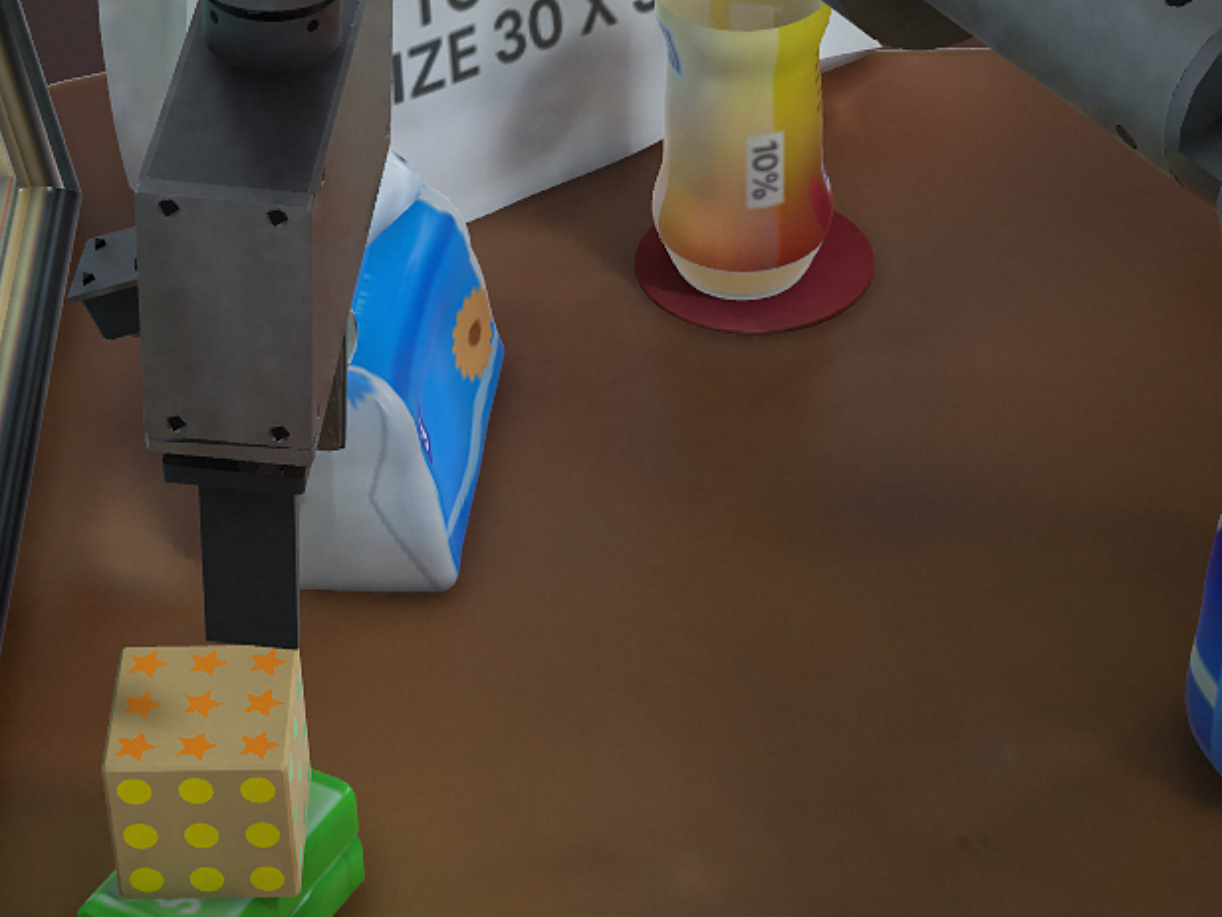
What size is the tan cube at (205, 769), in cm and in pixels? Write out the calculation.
Actual span ≈ 7.4 cm
Edge pixels: (203, 647), (208, 896)
Span in the image = √((208 - 203)² + (896 - 647)²) = 249 px
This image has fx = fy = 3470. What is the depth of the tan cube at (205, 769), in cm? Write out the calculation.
Depth = focal length · actual span / span in the image = 3470 · 7.4 / 249 = 103.1 cm
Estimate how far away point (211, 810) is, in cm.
101.6
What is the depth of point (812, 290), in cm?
134.7
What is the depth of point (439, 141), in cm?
137.3
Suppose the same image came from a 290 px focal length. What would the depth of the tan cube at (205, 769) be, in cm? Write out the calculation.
Depth = focal length · actual span / span in the image = 290 · 7.4 / 249 = 8.6 cm
